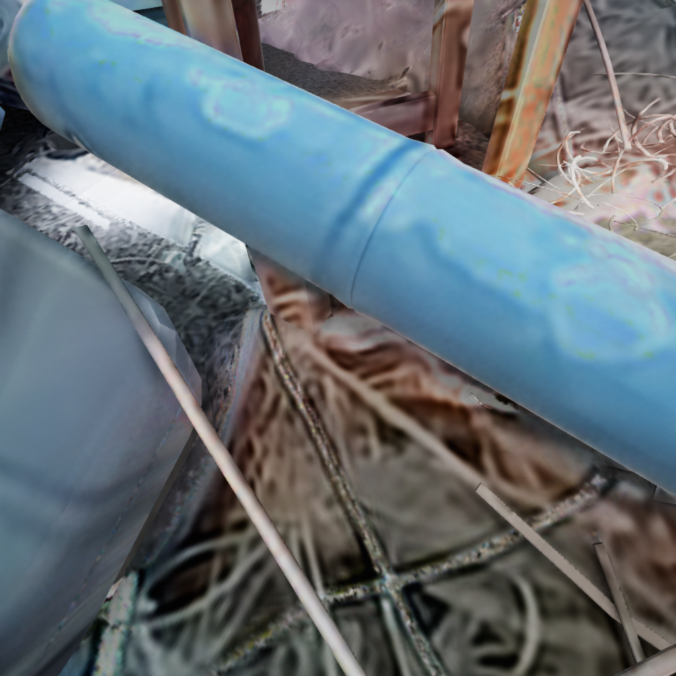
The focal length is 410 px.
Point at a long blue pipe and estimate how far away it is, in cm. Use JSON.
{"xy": [593, 343], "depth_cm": 12.7}
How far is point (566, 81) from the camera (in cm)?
39.2
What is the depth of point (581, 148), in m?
0.355
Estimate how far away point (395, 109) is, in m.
0.403
